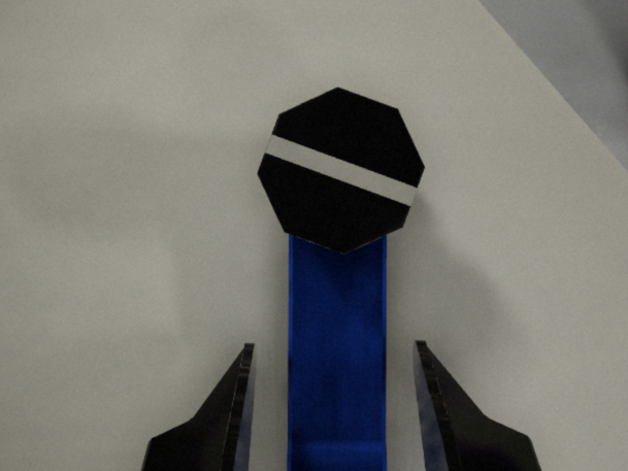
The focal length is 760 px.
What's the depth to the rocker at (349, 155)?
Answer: About 11.6cm.
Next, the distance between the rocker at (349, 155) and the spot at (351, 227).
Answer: About 1.1cm.
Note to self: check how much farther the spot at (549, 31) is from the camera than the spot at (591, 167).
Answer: About 47.6cm.
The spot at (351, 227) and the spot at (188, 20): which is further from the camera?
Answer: The spot at (188, 20).
